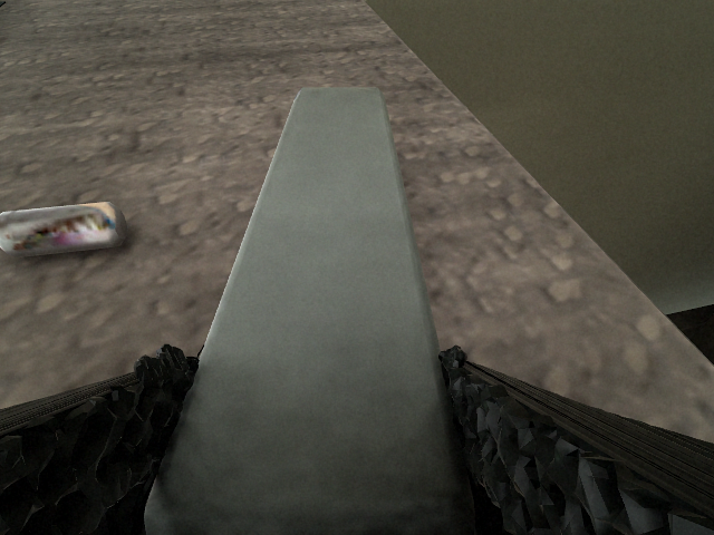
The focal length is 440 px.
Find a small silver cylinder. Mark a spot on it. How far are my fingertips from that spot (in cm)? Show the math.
Where the fingertips would meet: pixel (321, 390), depth ≈ 7.8 cm
Small silver cylinder: pixel (15, 241), depth ≈ 14.2 cm
Ahead = object depth - fingertip depth = 14.2 - 7.8 = 6.4 cm
Right of the fingertips ≈ -10.4 cm
Down from the fingertips ≈ -3.0 cm
Straight-line distance = √(ahead² + right² + down²) = √(6.4² + (-10.4)² + (-3.0)²) = 12.6 cm
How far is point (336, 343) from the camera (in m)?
0.074
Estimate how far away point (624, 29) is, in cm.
63.7
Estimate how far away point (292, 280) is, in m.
0.088
